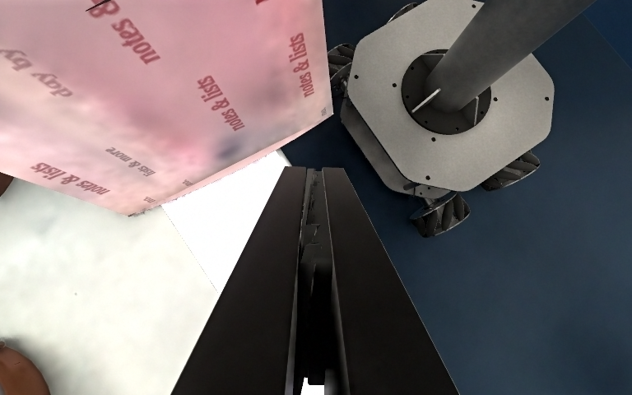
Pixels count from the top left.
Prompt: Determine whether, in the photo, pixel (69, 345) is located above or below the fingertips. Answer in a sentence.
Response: Pixel (69, 345) appears below the fingertips in the photo.

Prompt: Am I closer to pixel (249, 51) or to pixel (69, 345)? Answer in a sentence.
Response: The hand is nearer to either pixel (249, 51) or pixel (69, 345), and that one is pixel (249, 51).

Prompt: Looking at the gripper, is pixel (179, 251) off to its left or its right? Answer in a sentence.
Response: Measured against the claw, pixel (179, 251) lies left.

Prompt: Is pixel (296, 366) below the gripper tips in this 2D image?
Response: Yes.

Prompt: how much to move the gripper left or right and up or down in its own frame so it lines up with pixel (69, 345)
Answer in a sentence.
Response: The sideways and vertical offset from the gripper's axis to pixel (69, 345) is 20.9 cm to the left and 16.5 cm down.

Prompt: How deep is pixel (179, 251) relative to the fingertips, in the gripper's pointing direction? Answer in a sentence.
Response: The approach-axis offset between the TCP and pixel (179, 251) is 12.4 cm.

